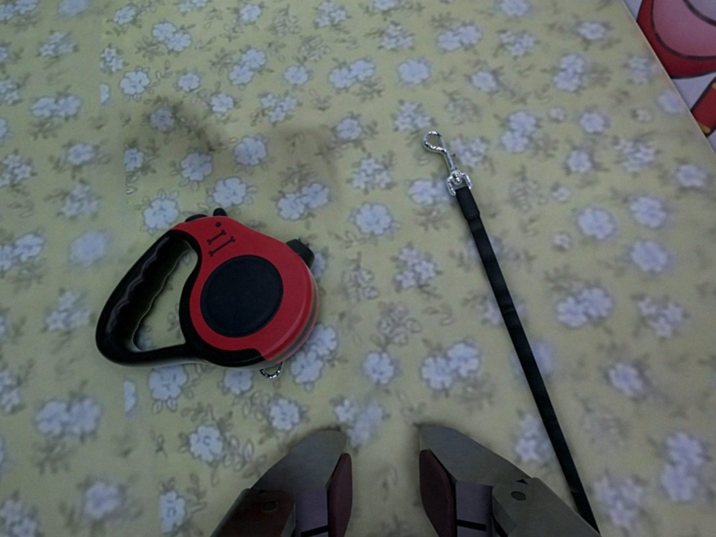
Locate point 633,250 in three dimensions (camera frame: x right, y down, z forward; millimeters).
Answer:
(182, -12, 228)

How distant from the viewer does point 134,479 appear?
0.634ft

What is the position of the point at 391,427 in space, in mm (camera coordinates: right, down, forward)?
(19, 92, 199)

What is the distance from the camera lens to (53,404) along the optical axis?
0.205 m

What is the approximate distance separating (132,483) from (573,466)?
242 millimetres

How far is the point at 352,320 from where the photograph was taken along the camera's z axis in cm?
21.7

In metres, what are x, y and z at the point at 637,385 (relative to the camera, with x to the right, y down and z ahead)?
(0.165, 0.070, 0.205)

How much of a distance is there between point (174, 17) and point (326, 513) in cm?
37.2

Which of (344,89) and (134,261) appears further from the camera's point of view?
(344,89)

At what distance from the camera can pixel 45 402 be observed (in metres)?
0.205

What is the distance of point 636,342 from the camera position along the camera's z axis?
21.2cm

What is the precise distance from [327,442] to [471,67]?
11.22 inches

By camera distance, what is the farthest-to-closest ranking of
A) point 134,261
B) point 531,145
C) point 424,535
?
point 531,145, point 134,261, point 424,535

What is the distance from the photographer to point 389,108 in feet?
0.859

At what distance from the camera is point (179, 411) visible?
0.203m

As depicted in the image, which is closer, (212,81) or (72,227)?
(72,227)

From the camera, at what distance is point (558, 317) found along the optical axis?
0.709 ft

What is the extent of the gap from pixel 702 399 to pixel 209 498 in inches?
11.35

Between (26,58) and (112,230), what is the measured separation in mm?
182

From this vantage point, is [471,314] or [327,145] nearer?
[471,314]

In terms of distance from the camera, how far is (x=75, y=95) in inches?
10.55

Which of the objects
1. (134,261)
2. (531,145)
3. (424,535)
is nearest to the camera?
(424,535)

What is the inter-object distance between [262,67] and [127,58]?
0.362 feet
